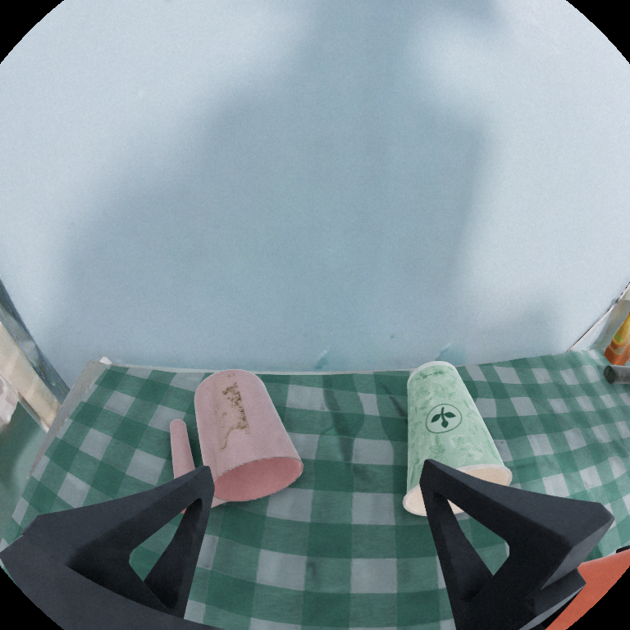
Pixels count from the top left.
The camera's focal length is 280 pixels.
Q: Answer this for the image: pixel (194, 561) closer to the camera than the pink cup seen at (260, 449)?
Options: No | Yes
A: Yes
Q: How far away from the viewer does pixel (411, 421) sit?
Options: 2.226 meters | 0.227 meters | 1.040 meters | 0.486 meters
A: 0.227 meters
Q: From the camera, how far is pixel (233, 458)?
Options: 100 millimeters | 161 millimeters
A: 161 millimeters
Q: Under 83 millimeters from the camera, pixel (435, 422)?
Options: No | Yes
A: No
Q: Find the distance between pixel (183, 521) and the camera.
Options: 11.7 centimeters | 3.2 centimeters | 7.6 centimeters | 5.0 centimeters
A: 7.6 centimeters
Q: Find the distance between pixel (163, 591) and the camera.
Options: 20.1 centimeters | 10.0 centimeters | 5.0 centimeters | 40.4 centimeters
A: 5.0 centimeters
